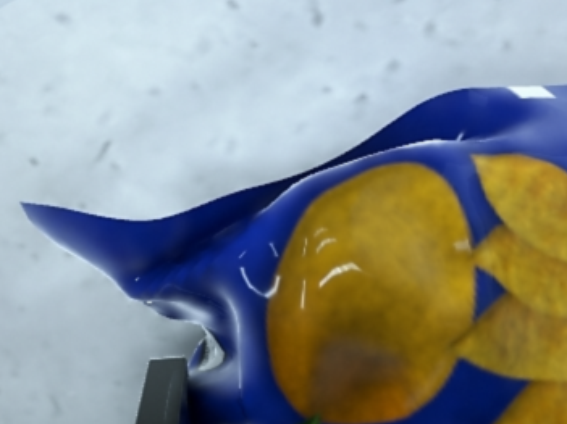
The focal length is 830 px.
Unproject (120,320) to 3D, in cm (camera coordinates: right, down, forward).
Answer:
(-3.4, 2.3, 17.2)

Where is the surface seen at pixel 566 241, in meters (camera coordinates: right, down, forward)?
(0.038, 0.004, 0.115)

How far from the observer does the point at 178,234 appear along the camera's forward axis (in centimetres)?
10.7

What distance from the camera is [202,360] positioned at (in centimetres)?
15.8

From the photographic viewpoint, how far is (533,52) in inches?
6.47

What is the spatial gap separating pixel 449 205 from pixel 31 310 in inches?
3.92

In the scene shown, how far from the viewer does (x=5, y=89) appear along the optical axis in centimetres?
15.8

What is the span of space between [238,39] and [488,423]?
0.09 metres

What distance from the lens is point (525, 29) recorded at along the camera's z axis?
0.16 metres

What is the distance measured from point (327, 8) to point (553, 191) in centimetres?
6.3

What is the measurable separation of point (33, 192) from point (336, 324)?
88 millimetres

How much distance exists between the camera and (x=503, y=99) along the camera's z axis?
130mm

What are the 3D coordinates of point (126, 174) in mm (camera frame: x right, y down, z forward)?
(-31, -7, 164)

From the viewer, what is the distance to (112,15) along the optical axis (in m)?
0.16

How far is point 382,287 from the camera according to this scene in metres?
0.10

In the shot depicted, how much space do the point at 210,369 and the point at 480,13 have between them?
0.278ft

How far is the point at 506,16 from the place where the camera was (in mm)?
162

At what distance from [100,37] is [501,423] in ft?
0.33
